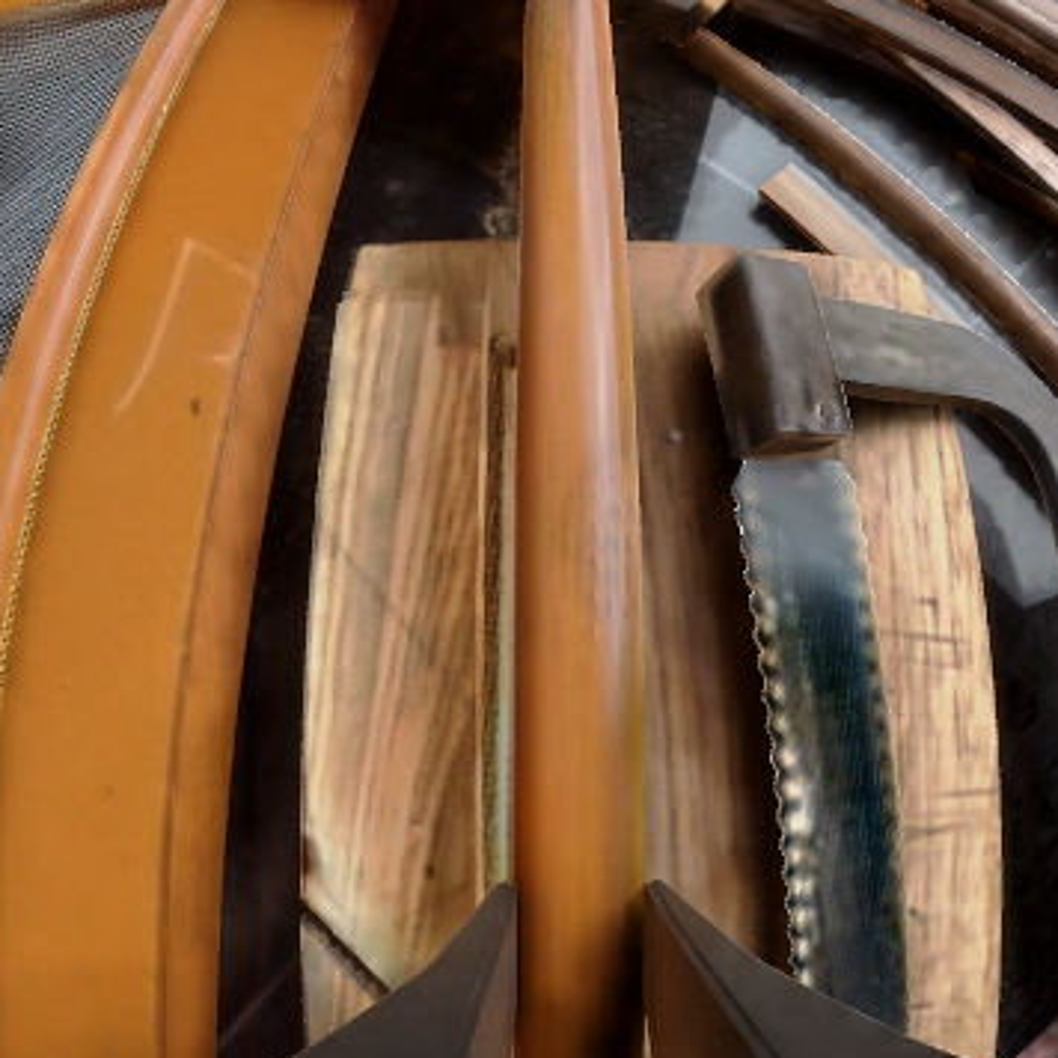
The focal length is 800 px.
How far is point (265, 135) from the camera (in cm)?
18.9
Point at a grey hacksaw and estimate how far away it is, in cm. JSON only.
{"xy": [792, 390], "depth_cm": 14.0}
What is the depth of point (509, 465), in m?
0.164
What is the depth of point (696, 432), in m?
0.161
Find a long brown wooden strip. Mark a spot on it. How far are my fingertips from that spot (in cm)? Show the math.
Where the fingertips would meet: at (572, 901), depth ≈ 11.2 cm
Long brown wooden strip: at (575, 268), depth ≈ 12.7 cm
Forward = object depth - fingertip depth = 12.7 - 11.2 = 1.5 cm
Right of the fingertips ≈ 0.1 cm
Down from the fingertips ≈ -9.9 cm
Total distance = √(forward² + right² + down²) = √(1.5² + 0.1² + (-9.9)²) = 10.0 cm
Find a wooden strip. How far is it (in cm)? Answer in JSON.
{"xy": [789, 191], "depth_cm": 21.6}
